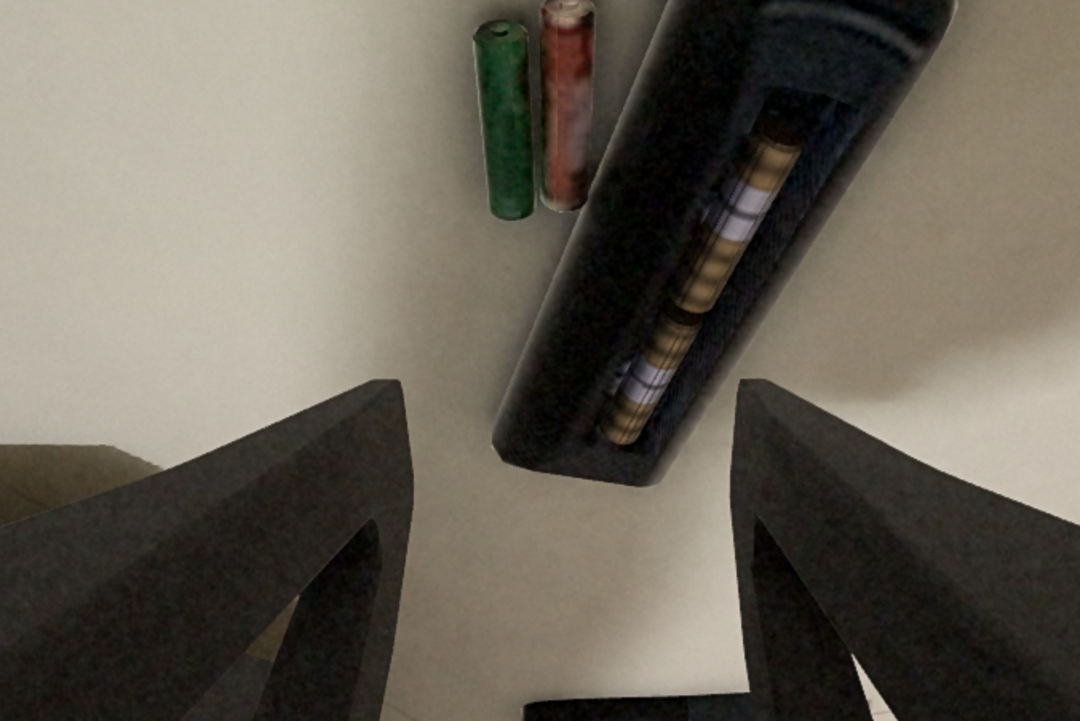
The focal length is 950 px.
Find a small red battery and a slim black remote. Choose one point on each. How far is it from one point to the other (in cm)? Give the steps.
Small red battery: at (556, 63), depth ≈ 17.7 cm
Slim black remote: at (748, 13), depth ≈ 16.0 cm
Difference across the image ≈ 3.3 cm
Depth difference = 17.7 - 16.0 = 1.7 cm
Distance = √(difference across the image² + depth difference²) = √(3.3² + 1.7²) = 3.7 cm
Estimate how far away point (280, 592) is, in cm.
6.0
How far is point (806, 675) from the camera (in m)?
0.077
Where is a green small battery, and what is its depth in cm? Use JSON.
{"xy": [510, 127], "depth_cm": 18.7}
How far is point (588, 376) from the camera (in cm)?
23.1
